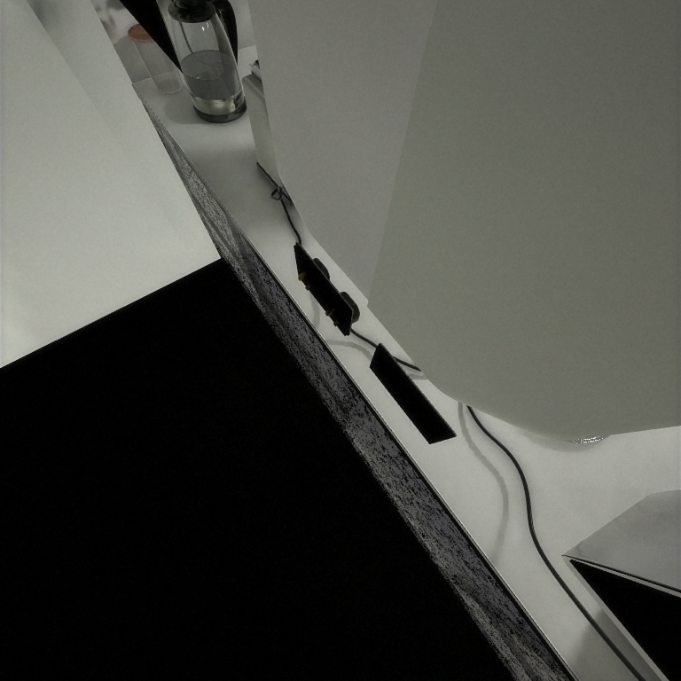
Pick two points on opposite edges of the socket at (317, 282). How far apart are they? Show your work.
Actual span ~ 14.8 cm
Endpoints: (294, 252), (351, 326)
Apparent span = sqrt((351 - 294)**2 + (326 - 252)**2) = 93 px
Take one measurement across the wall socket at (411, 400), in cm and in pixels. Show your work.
Actual span ~ 14.0 cm
Endpoints: (373, 354), (444, 440)
Apparent span = sqrt((444 - 373)**2 + (440 - 354)**2) = 112 px
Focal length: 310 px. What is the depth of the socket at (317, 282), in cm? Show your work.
Depth = focal length * actual span / apparent span = 310 * 14.8 / 93 = 49.3 cm
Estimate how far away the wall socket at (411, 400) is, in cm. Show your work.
Depth = focal length * actual span / apparent span = 310 * 14.0 / 112 = 38.8 cm
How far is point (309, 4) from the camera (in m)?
0.192
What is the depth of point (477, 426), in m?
0.609
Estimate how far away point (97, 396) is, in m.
1.496
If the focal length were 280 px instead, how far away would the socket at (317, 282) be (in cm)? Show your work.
Depth = focal length * actual span / apparent span = 280 * 14.8 / 93 = 44.6 cm
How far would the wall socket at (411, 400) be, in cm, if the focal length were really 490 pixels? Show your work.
Depth = focal length * actual span / apparent span = 490 * 14.0 / 112 = 61.2 cm
